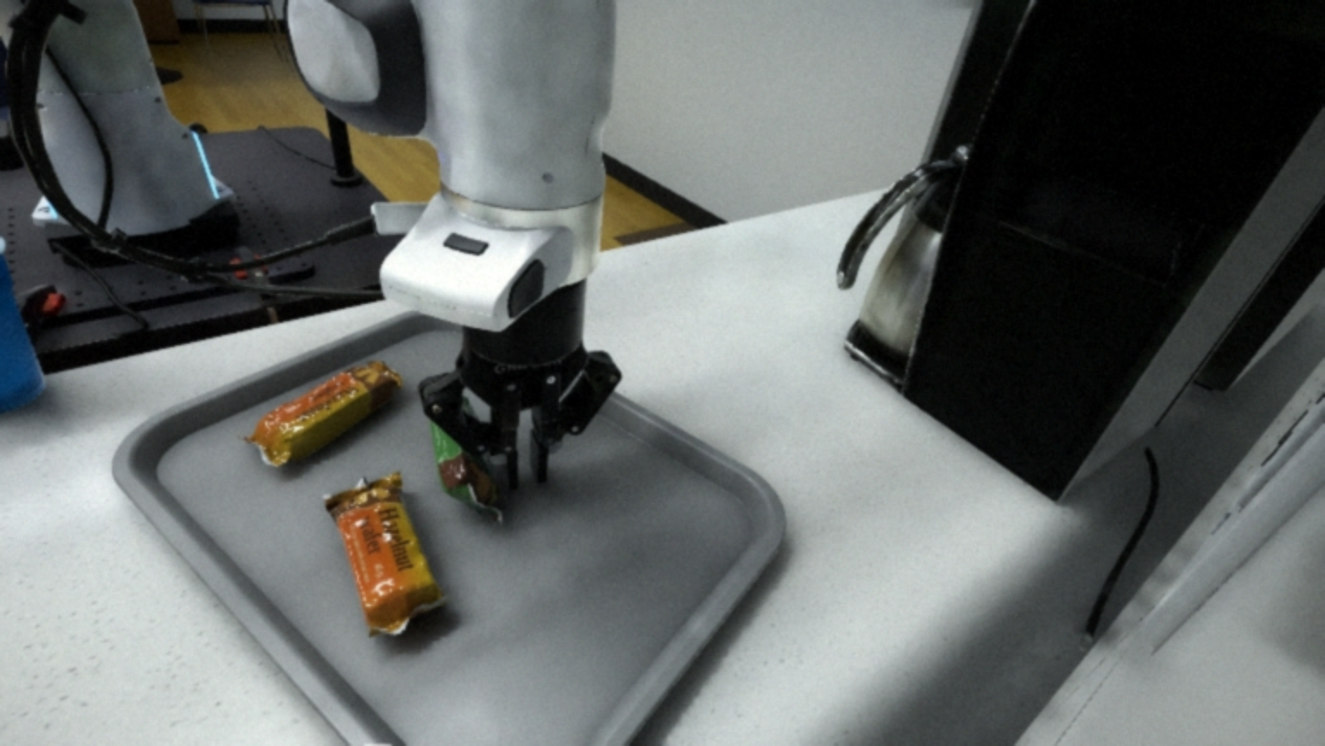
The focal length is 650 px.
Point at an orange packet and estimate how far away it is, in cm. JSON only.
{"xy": [347, 391], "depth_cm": 50.4}
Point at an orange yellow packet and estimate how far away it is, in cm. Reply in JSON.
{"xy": [361, 524], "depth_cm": 40.4}
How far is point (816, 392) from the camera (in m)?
0.622
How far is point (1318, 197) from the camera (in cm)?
48.7
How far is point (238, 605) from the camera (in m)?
0.361
